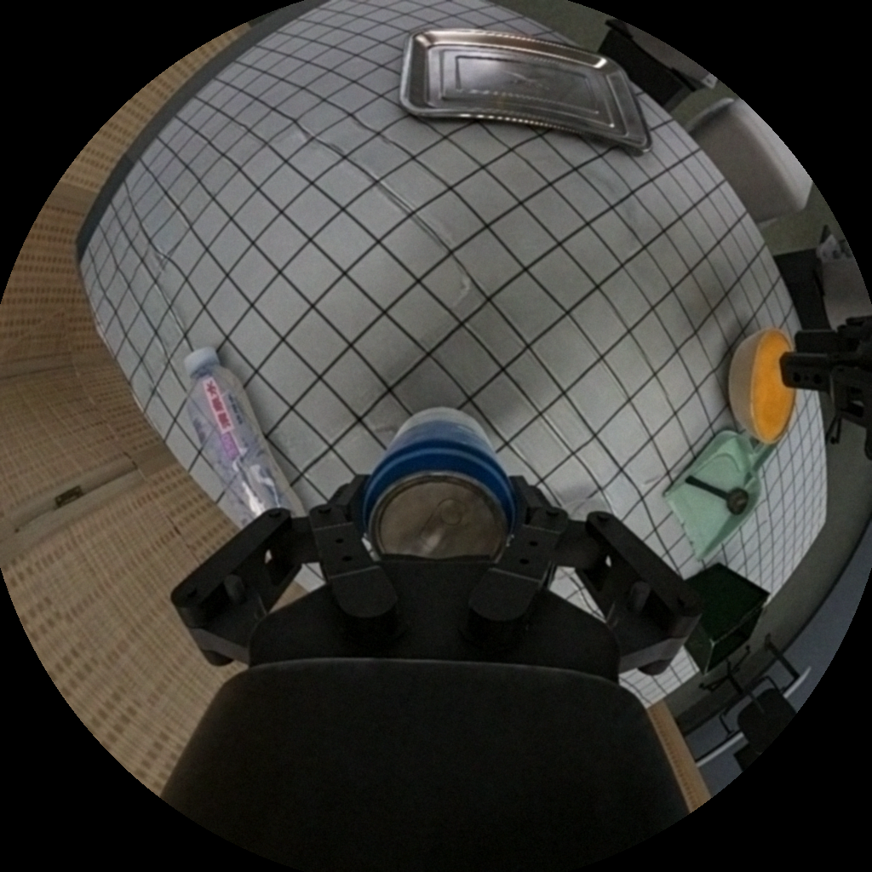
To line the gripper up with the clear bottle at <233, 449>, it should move 0.161 m left and 0.004 m up.
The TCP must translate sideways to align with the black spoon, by 0.382 m right.
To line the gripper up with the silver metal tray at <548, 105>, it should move 0.107 m right and 0.340 m up.
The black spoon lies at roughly 0.259 m from the camera.
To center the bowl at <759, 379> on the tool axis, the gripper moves 0.303 m right and 0.073 m up.
